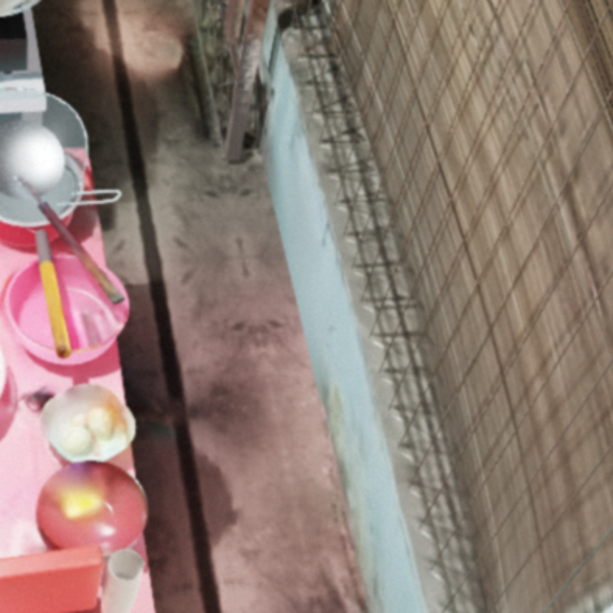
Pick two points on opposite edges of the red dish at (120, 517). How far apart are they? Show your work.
Actual size: about 17.7 cm
Edges: (39, 497), (147, 517)
Size in pixels = sqrt((147 - 39)^2 + (517 - 497)^2) = 110 px
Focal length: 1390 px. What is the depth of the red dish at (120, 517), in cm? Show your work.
Depth = focal length * actual size / size in pixels = 1390 * 17.7 / 110 = 223.7 cm
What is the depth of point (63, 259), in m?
2.510
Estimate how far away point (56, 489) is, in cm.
227.3
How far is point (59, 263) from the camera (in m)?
2.517
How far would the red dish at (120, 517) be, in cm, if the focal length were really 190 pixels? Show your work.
Depth = focal length * actual size / size in pixels = 190 * 17.7 / 110 = 30.6 cm
